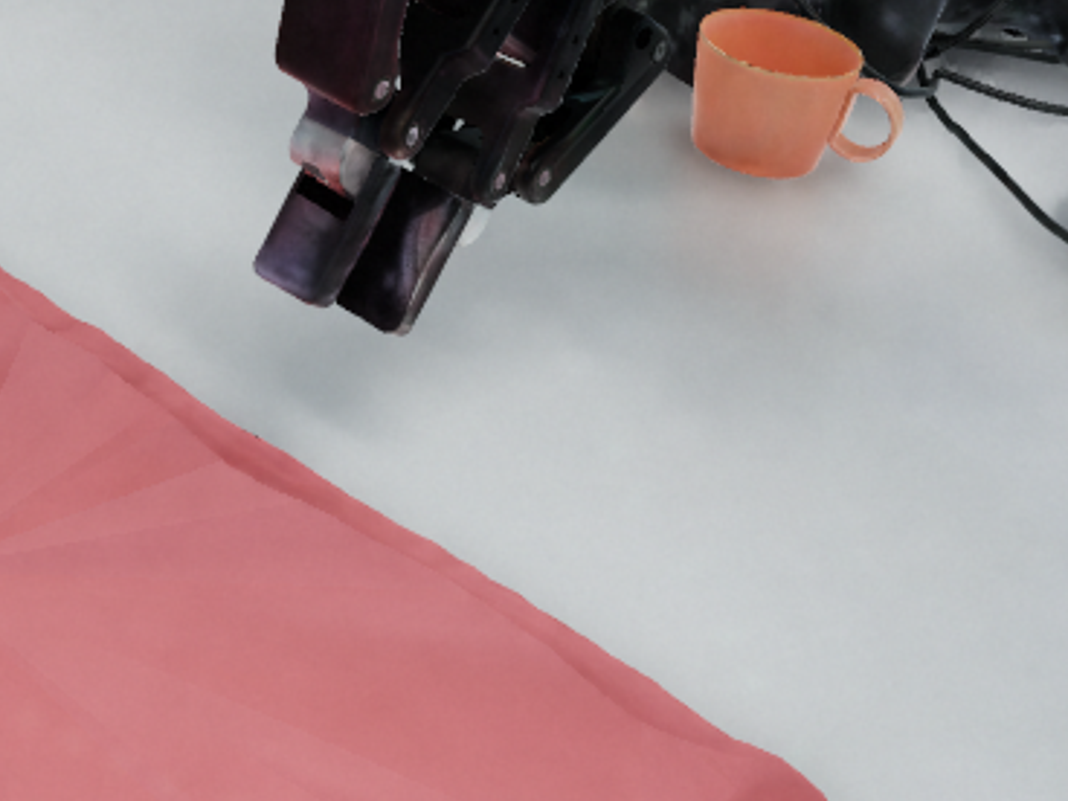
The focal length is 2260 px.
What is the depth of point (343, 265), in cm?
51.6
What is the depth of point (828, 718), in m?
0.519
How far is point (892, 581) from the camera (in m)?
0.574
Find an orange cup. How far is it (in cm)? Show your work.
Position in the image: (744, 126)
Edge pixels: (694, 90), (899, 100)
Size in the image = sqrt((899 - 694)^2 + (100 - 90)^2) = 205 px
Actual size: about 7.0 cm
Depth = focal length * actual size / size in the image = 2260 * 7.0 / 205 = 77.2 cm
